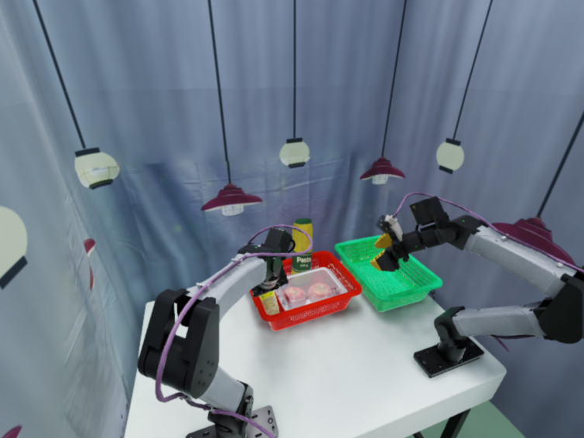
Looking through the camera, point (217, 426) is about 595 millimeters away.
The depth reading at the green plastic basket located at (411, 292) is 926 millimeters.
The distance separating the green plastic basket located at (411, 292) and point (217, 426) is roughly 668 millimeters.
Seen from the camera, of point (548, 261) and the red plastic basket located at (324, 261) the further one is the red plastic basket located at (324, 261).
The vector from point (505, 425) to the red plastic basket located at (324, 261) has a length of 1209 millimeters.
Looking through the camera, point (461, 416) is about 916 millimeters away.
